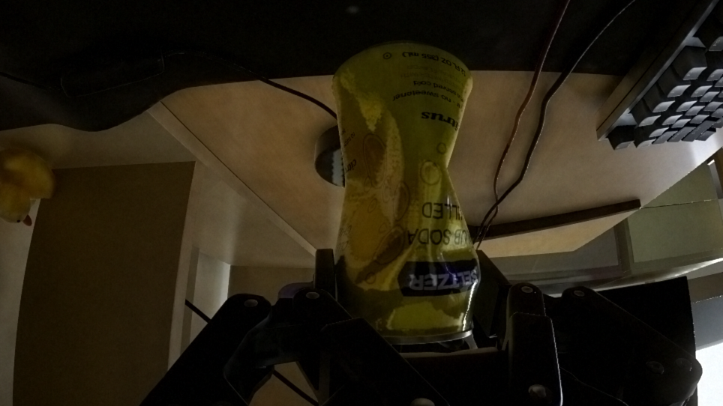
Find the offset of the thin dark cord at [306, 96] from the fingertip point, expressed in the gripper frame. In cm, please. 4.4 to the left, 7.1 up, 9.4 forward
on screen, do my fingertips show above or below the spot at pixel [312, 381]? above
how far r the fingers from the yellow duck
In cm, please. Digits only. 39.3
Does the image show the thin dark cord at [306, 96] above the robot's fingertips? yes
